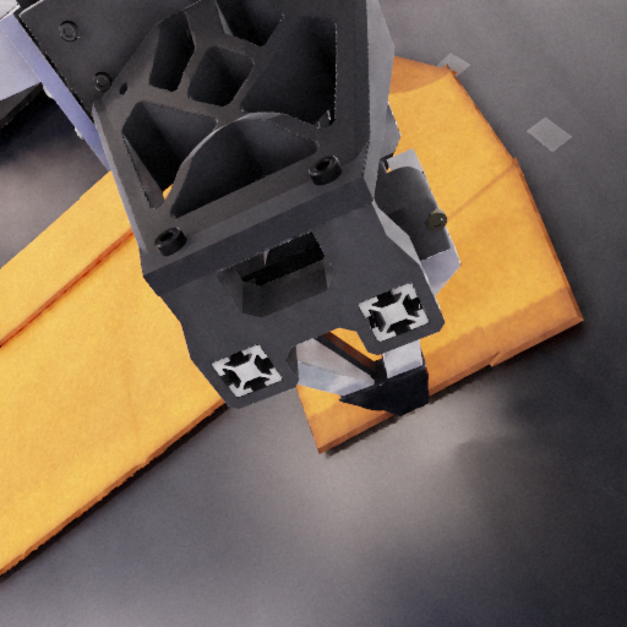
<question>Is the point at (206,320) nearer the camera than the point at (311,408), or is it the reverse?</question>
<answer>point at (206,320)</answer>
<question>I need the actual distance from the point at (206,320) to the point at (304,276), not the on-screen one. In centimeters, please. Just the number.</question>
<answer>2.0</answer>
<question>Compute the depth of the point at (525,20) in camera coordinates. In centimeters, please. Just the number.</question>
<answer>31.2</answer>
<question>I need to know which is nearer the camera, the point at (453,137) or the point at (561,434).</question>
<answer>point at (561,434)</answer>
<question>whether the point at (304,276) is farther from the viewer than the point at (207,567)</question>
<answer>no</answer>
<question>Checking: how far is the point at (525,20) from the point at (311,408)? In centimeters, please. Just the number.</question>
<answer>21.2</answer>
